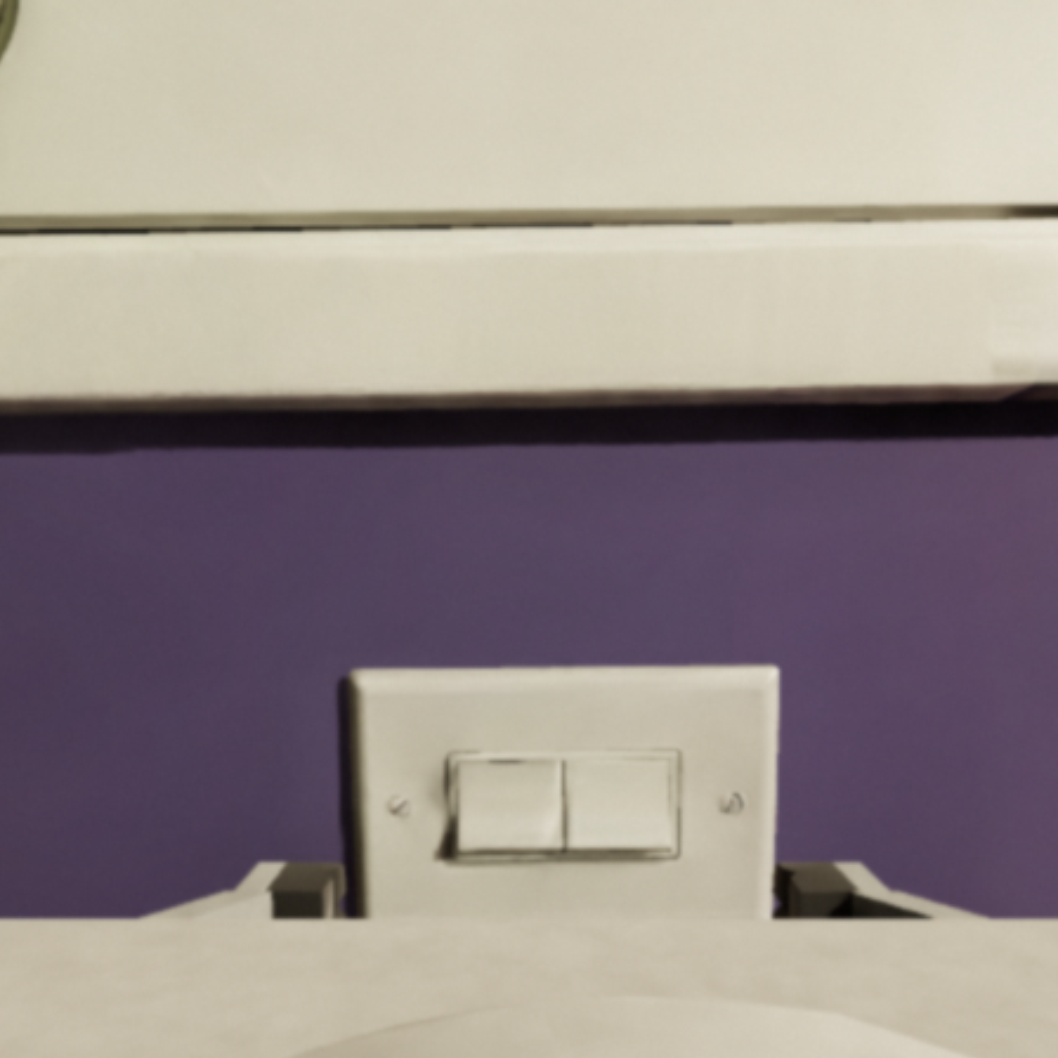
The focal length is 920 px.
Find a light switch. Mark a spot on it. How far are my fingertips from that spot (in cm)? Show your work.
Where the fingertips would meet: pixel (558, 900), depth ≈ 16.7 cm
Light switch: pixel (390, 714), depth ≈ 26.6 cm
Forward = object depth − fingertip depth = 26.6 − 16.7 = 9.9 cm
Right of the fingertips ≈ -4.6 cm
Down from the fingertips ≈ -2.2 cm
Distance = √(forward² + right² + down²) = √(9.9² + (-4.6)² + (-2.2)²) = 11.1 cm
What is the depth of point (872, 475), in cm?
26.2
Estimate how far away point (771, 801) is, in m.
0.270
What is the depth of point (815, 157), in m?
0.249
